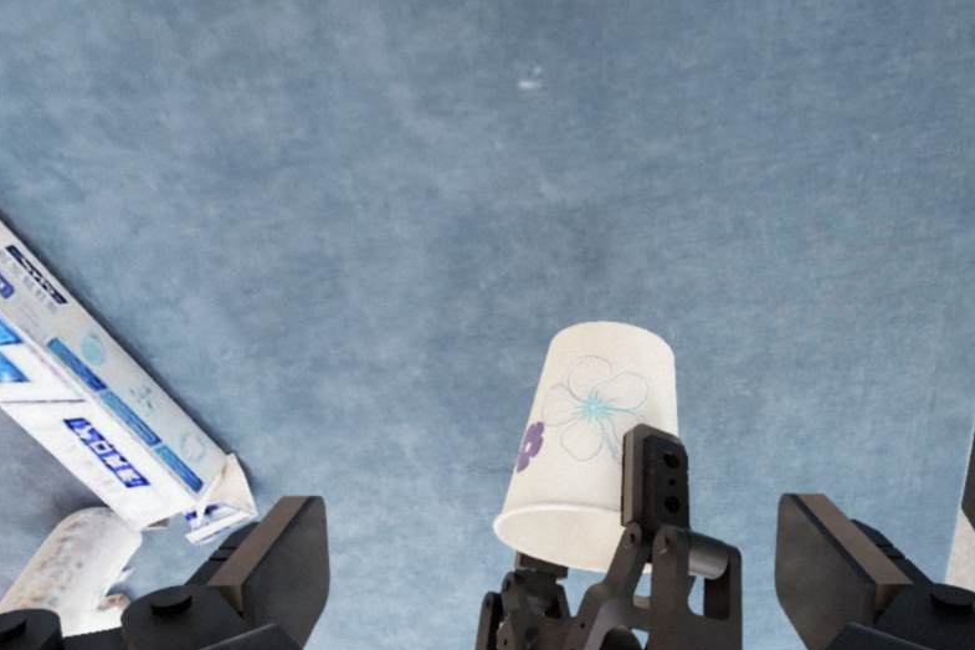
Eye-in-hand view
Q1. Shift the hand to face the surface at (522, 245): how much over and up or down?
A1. 10 mm to the left, then 41 mm up

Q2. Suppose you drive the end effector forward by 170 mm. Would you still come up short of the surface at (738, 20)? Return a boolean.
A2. true

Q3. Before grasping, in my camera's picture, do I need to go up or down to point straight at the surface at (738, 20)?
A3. up

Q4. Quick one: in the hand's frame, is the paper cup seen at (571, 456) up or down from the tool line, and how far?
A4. 25 mm down

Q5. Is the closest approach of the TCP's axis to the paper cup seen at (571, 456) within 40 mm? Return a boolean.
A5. true

